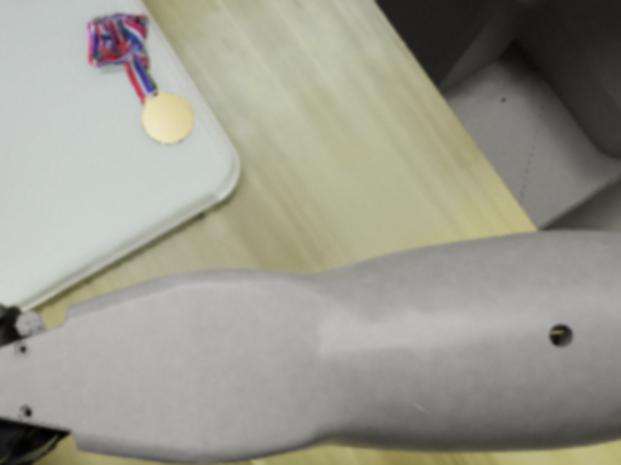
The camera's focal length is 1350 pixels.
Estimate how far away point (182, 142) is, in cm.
102.0
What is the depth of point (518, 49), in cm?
157.7
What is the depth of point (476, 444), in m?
0.636
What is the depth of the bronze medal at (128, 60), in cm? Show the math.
Physical size ≈ 10.9 cm
Endpoints: (106, 14), (168, 144)
Apparent size = √((168 − 106)² + (144 − 14)²) = 144 px
Distance from the camera = focal length × physical size ÷ apparent size = 1350 × 10.9 ÷ 144 = 102.2 cm
